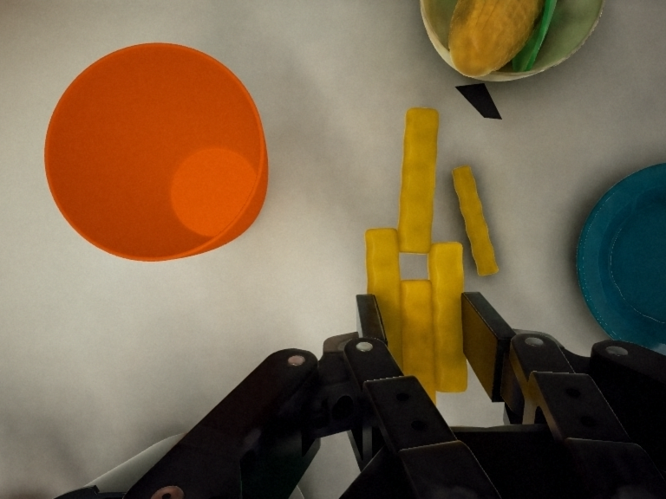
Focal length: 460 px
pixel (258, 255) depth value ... 23.7 centimetres
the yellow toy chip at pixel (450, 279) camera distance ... 16.7 centimetres
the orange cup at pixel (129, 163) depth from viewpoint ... 20.5 centimetres
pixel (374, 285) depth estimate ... 16.7 centimetres
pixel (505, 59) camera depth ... 19.8 centimetres
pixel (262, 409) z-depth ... 9.8 centimetres
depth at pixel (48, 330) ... 23.6 centimetres
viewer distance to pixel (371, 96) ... 24.0 centimetres
